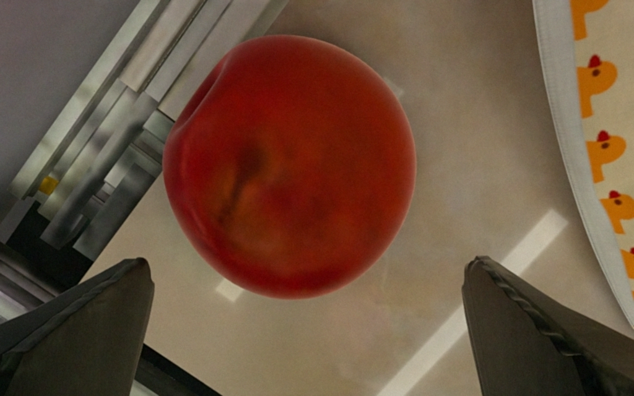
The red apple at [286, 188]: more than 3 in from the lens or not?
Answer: Yes.
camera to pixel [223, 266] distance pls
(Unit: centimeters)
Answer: About 15.6 cm.
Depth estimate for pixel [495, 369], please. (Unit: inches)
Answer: About 4.9 in.
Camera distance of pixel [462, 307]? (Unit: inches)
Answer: About 9.0 in.
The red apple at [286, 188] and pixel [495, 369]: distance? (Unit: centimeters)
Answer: About 6.3 cm.
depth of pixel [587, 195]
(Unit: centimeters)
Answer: About 16.6 cm.
